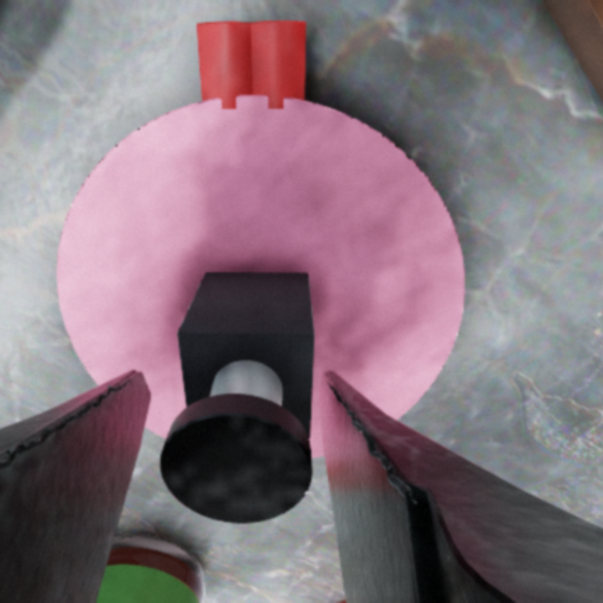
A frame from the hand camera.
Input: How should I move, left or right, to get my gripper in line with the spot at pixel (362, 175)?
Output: Right
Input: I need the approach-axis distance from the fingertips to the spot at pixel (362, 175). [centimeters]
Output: 2.4 centimeters
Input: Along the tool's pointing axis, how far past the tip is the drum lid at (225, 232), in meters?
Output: 0.021 meters
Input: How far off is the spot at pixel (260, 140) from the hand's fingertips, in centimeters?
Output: 5.4 centimeters
